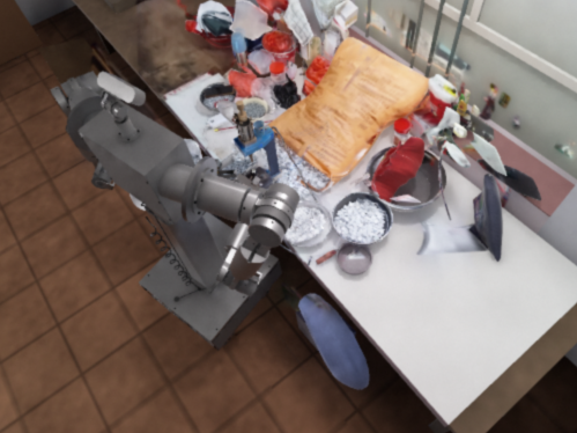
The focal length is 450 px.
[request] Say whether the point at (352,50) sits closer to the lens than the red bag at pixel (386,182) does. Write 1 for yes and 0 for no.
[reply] 0
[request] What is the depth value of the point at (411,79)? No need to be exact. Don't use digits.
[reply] two hundred twenty centimetres
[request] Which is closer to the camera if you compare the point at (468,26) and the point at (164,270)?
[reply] the point at (468,26)
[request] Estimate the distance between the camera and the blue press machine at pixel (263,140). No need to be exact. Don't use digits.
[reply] two hundred one centimetres
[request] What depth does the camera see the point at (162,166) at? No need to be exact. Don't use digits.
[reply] one hundred thirty-seven centimetres
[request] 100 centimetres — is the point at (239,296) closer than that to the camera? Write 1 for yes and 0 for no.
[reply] 0
